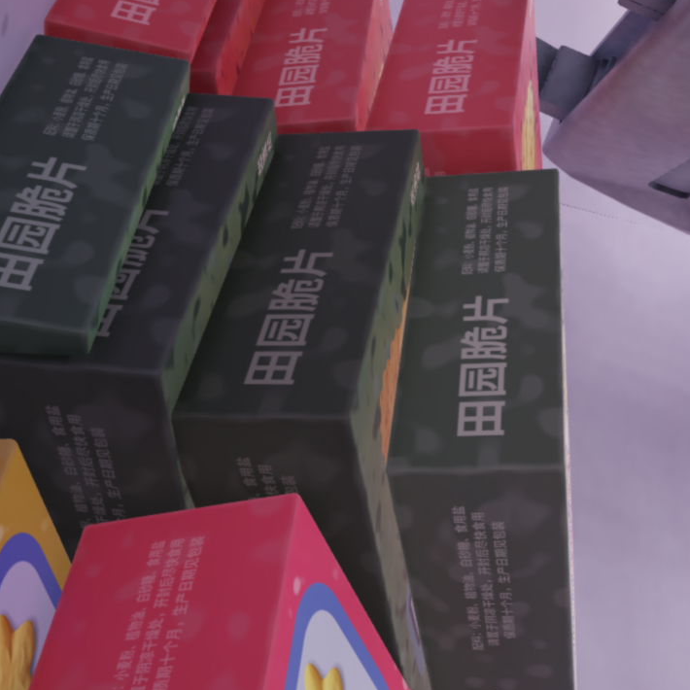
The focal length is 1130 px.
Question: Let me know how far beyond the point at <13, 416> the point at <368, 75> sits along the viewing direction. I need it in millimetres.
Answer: Close to 93 millimeters.

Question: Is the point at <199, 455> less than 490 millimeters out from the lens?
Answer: yes

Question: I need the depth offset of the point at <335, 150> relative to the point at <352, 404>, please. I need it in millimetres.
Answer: Roughly 65 millimeters farther from the camera.

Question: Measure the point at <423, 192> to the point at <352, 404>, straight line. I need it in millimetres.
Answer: Best guess: 86 millimeters.

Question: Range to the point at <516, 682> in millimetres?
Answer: Estimated at 241 millimeters.

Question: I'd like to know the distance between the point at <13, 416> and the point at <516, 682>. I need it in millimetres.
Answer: Just about 121 millimeters.

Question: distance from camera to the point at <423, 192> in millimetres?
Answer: Somewhere near 262 millimeters.

